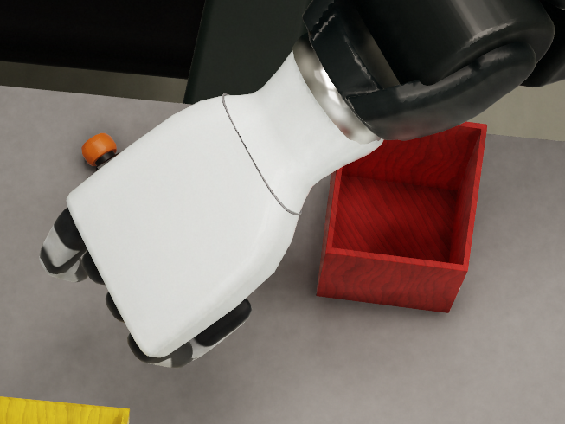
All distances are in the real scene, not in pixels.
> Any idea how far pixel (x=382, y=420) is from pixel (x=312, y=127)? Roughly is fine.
10 inches
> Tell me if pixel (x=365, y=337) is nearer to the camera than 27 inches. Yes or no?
no
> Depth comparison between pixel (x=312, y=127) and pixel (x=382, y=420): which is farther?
pixel (x=382, y=420)
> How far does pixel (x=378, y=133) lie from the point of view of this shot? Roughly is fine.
29 inches
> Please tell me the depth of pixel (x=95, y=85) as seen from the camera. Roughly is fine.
71 inches
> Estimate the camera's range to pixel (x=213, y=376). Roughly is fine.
37 inches
